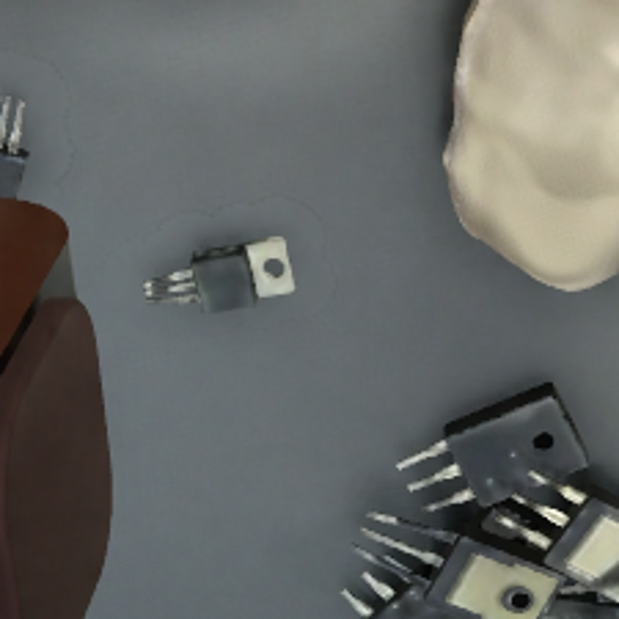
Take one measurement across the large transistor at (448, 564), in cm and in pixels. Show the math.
Actual span ≈ 3.6 cm
Endpoints: (357, 530), (549, 603)
Apparent span = sqrt((549 - 357)^2 + (603 - 530)^2) = 205 px
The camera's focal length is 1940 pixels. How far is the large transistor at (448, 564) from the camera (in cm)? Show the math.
Distance = focal length * actual span / apparent span = 1940 * 3.6 / 205 = 34.1 cm
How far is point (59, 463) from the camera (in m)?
0.17
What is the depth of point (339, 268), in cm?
32.5
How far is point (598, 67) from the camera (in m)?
0.28
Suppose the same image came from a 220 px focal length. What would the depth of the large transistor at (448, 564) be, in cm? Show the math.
Distance = focal length * actual span / apparent span = 220 * 3.6 / 205 = 3.9 cm
